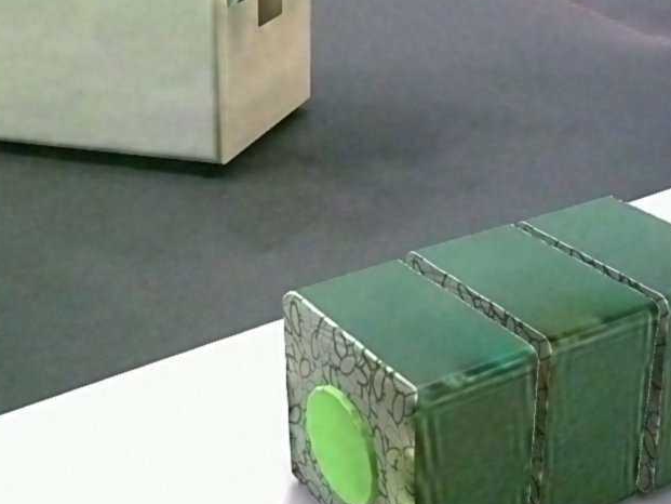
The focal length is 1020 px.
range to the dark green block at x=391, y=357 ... 14.1 centimetres
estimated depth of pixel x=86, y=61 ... 31.9 centimetres
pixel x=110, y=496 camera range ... 17.3 centimetres
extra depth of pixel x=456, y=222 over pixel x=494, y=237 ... 11.1 centimetres
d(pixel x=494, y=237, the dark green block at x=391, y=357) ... 4.3 centimetres
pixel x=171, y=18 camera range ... 30.2 centimetres
